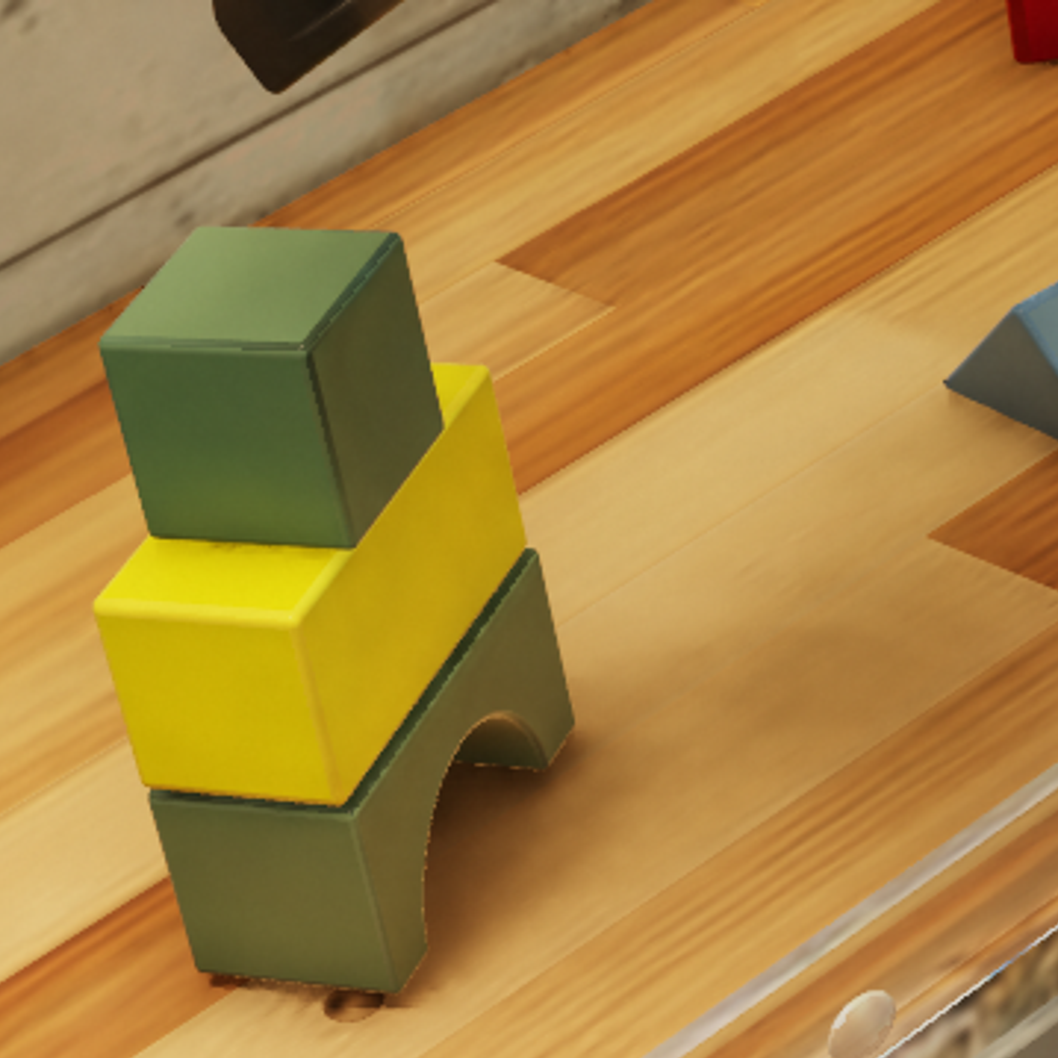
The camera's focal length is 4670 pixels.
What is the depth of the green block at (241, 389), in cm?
60.2
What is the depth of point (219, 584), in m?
0.568
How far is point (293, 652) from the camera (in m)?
0.561
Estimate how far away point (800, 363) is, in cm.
70.6
